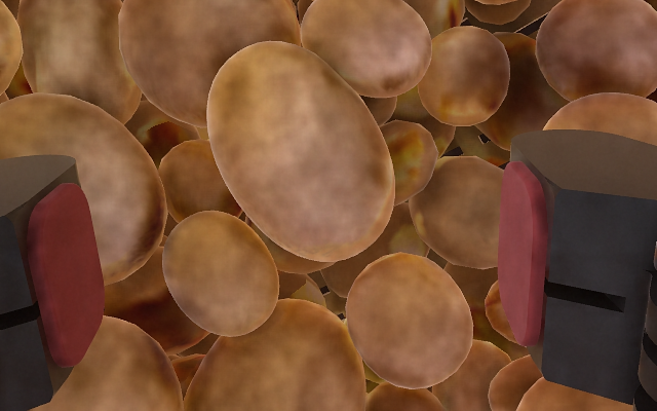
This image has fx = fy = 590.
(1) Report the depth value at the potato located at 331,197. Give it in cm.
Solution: 18.3 cm
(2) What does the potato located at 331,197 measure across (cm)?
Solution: 5.2 cm
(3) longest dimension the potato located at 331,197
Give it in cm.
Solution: 7.7 cm
